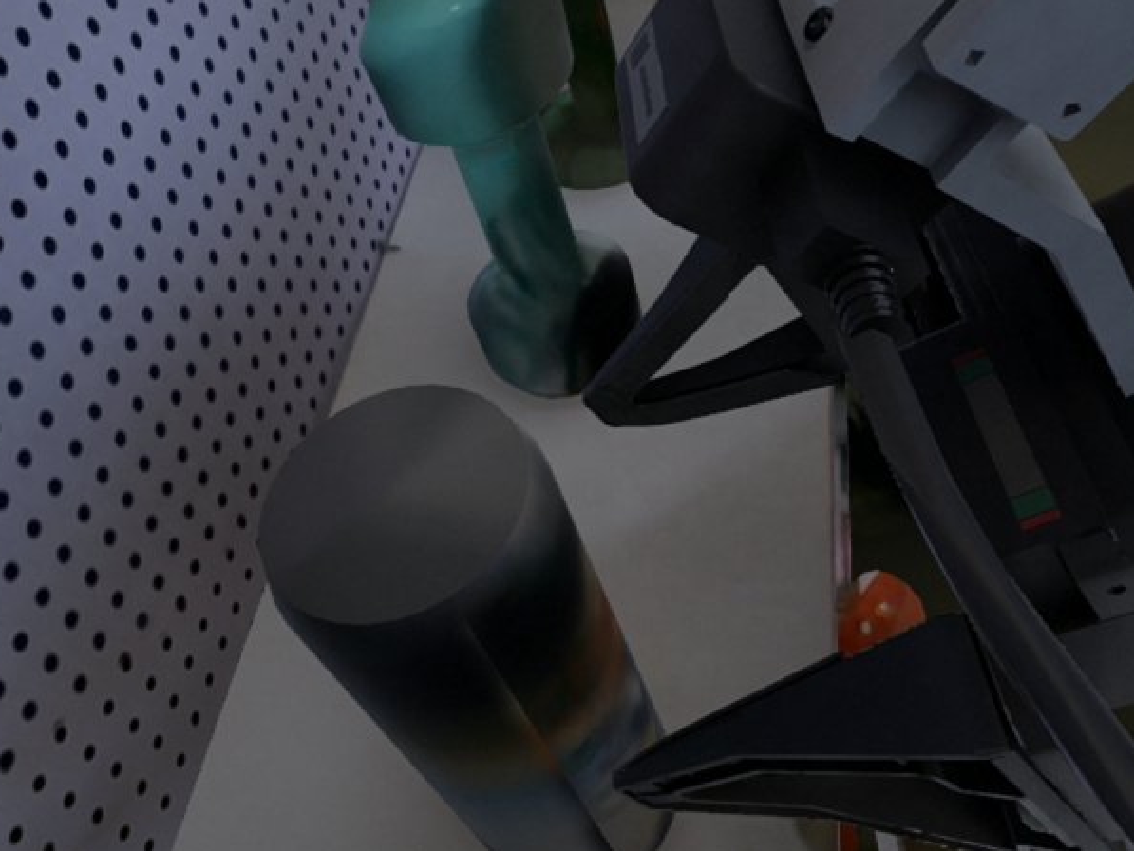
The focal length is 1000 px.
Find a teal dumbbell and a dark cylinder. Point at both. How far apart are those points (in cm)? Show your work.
Teal dumbbell: at (449, 52), depth ~ 32.6 cm
Dark cylinder: at (491, 646), depth ~ 19.9 cm
Difference across the image ~ 16.9 cm
Depth difference = 32.6 - 19.9 = 12.7 cm
Straight-line distance = sqrt(difference across the image**2 + depth difference**2) = sqrt(16.9**2 + 12.7**2) = 21.1 cm
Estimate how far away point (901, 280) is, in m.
0.123
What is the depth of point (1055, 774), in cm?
13.1
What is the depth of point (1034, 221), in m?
0.126
